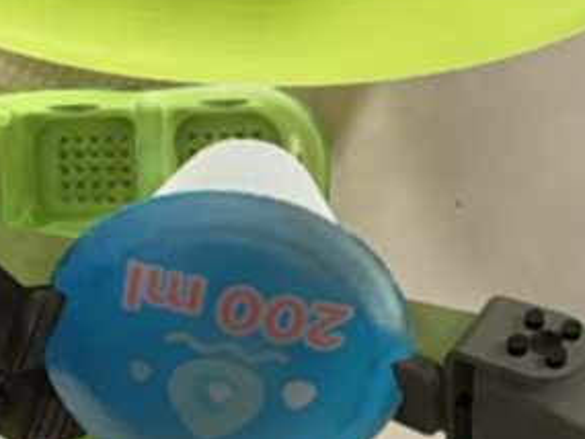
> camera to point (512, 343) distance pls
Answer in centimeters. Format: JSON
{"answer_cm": 9.6}
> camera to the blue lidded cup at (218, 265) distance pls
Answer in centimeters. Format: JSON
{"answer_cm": 10.1}
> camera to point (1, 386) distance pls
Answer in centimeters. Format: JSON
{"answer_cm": 11.9}
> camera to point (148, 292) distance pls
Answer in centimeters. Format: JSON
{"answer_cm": 10.3}
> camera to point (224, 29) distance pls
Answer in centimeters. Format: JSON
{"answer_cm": 10.2}
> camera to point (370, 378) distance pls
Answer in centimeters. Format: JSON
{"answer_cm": 11.2}
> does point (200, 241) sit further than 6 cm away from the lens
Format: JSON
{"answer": true}
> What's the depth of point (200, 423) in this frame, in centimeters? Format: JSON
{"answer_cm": 11.5}
